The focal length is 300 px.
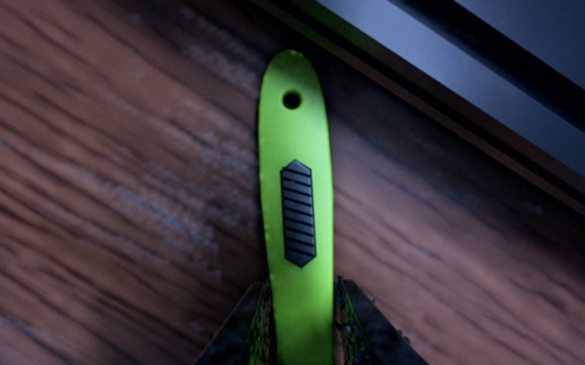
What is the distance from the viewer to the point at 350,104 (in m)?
0.092

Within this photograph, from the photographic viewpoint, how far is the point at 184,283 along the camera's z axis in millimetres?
101

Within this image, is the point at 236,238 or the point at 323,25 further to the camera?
the point at 236,238

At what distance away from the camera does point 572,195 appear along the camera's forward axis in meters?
0.076

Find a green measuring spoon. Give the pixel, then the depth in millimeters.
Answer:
(284, 153), 82 millimeters

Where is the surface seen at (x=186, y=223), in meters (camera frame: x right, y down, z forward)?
(-0.034, 0.013, 0.098)

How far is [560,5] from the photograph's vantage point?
56 millimetres

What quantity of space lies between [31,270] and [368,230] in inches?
4.42

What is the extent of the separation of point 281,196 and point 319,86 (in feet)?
0.105

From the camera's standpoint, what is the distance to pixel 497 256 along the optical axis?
0.323 feet

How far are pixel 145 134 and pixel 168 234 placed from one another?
32 mm

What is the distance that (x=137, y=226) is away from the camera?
0.324 ft

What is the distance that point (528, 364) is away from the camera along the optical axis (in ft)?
0.340

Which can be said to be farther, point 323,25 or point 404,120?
point 404,120

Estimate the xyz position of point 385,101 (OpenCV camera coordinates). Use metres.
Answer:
(0.028, -0.025, 0.092)

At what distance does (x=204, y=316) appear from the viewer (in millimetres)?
103

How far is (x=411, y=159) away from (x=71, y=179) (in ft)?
0.351
